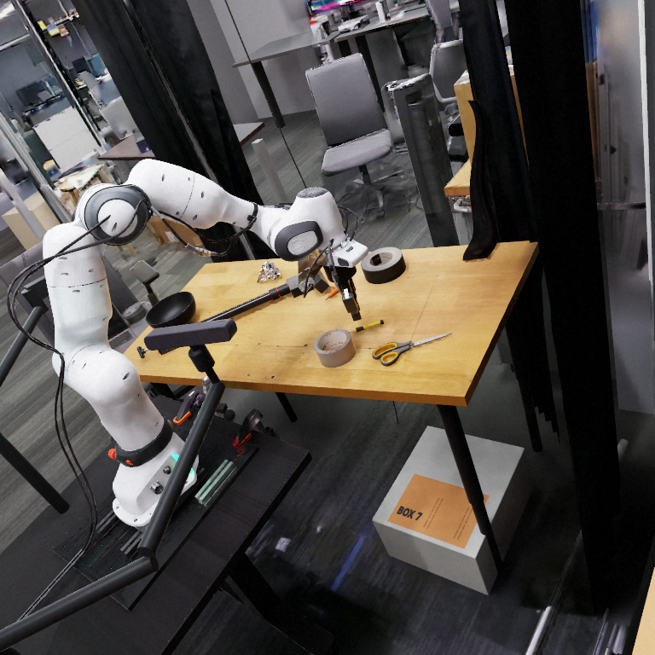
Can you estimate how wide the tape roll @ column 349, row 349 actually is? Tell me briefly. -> Roughly 0.3 ft.
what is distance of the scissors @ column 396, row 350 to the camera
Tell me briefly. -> 4.6 ft.
